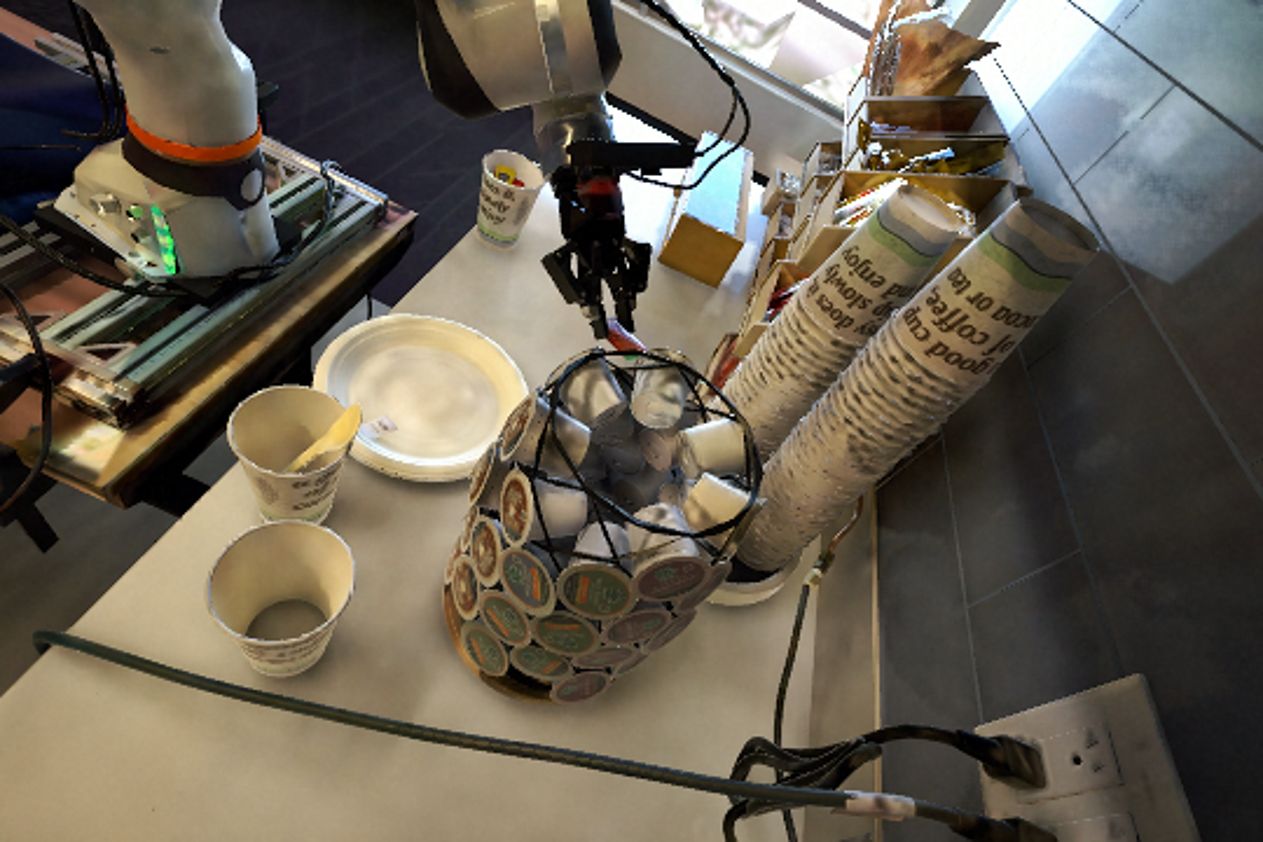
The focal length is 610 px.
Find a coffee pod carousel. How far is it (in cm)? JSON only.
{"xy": [642, 525], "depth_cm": 34.5}
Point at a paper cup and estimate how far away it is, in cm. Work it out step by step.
Pixel: (497, 197)
Endpoints: (479, 242), (522, 156)
Size in pixels = √((522 − 479)² + (242 − 156)²) = 96 px
True size ≈ 13.2 cm
Depth = focal length × true size ÷ size in pixels = 610 × 13.2 ÷ 96 = 83.9 cm
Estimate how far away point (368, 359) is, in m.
0.69
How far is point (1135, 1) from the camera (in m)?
0.68
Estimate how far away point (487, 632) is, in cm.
47.7
